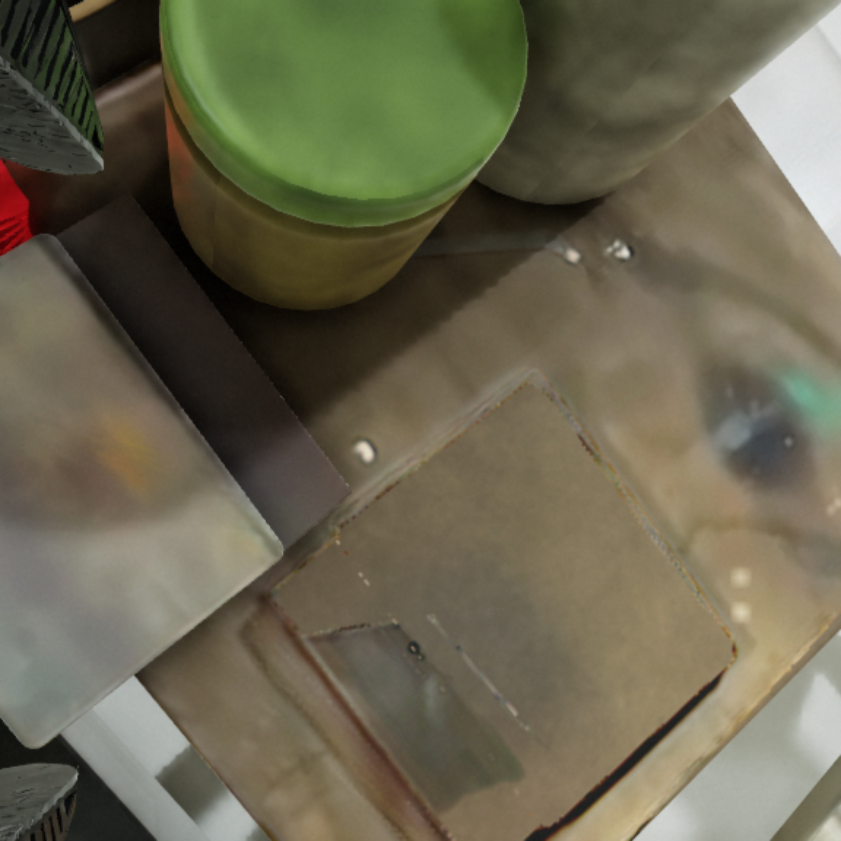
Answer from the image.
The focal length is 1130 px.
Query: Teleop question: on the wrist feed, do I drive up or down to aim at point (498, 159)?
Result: up
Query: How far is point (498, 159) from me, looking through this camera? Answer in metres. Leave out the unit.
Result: 0.363
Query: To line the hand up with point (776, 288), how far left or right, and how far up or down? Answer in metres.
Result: 0.137 to the right; 0.068 up
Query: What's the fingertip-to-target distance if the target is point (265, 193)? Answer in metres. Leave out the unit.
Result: 0.085
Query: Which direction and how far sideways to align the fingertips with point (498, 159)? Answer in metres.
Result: 0.043 to the right
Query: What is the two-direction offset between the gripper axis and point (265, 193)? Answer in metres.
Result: 0.005 to the right; 0.063 up
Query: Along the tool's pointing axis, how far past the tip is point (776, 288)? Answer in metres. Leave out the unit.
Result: 0.233
